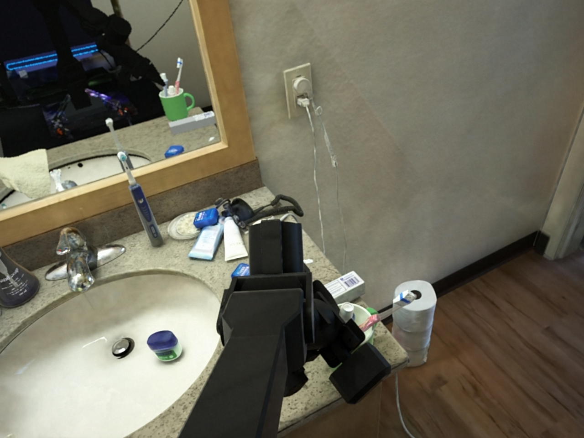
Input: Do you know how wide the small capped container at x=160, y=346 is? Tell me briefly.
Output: About 55 mm.
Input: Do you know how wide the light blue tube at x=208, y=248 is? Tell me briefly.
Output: About 49 mm.
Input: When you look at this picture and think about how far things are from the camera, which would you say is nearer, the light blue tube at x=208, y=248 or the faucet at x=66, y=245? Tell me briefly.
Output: The faucet, I think.
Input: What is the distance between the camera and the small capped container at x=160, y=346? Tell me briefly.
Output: Roughly 809 mm from the viewpoint.
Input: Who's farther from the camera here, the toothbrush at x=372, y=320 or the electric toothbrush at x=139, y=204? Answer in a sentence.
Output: It's the electric toothbrush.
